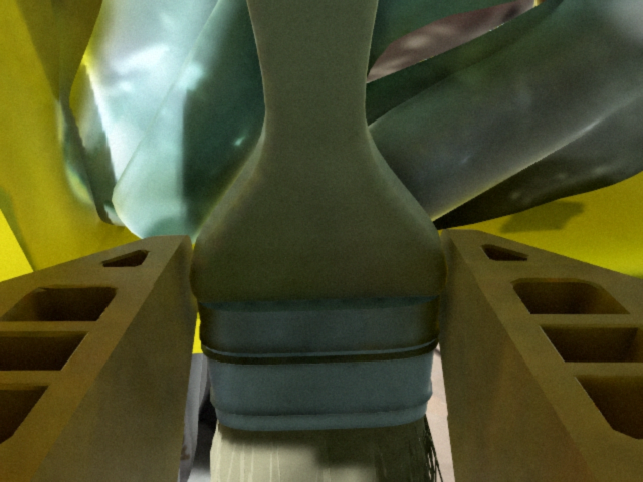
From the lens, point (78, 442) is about 6.8 centimetres away.
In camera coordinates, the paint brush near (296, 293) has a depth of 11.0 centimetres.
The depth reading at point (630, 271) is 14.4 centimetres.
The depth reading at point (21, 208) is 14.0 centimetres.
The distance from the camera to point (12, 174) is 13.8 centimetres.
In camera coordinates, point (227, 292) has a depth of 10.9 centimetres.
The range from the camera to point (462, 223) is 13.8 centimetres.
